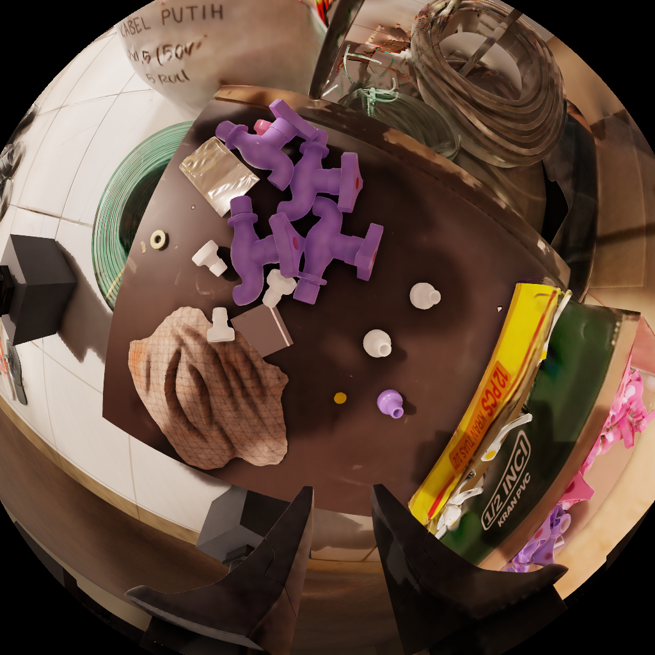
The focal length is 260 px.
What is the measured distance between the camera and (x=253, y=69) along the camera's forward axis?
168 millimetres

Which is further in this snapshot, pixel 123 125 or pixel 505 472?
pixel 123 125

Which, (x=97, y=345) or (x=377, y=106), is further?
(x=97, y=345)

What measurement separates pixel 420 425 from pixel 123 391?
34.2cm

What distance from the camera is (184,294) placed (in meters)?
0.214

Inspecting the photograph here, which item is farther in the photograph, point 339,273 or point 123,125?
point 123,125

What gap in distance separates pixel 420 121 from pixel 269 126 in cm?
24.4

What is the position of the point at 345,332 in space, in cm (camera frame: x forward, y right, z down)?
(23.2, 1.6, 0.5)

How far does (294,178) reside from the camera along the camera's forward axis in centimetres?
18.2

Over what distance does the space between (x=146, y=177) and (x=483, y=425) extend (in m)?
0.444

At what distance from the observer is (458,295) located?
9.25 inches

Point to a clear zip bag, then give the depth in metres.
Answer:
[259,328], 0.223 metres

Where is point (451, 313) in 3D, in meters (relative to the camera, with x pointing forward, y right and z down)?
(0.237, 0.125, -0.015)

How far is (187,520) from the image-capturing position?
1.336 ft

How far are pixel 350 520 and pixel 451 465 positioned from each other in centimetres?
34.7

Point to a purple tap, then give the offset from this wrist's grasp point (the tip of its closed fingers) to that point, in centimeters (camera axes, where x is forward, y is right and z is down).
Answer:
[286, 254], offset (8.6, -3.6, -12.2)

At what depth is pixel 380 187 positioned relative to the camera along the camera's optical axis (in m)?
0.212

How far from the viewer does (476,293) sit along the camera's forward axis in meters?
0.236

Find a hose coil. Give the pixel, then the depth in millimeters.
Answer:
(526,139), 222 millimeters

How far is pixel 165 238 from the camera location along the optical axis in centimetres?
20.0

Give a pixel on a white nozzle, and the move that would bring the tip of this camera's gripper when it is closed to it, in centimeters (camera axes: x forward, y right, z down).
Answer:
(217, 330), offset (10.7, -9.8, -6.7)
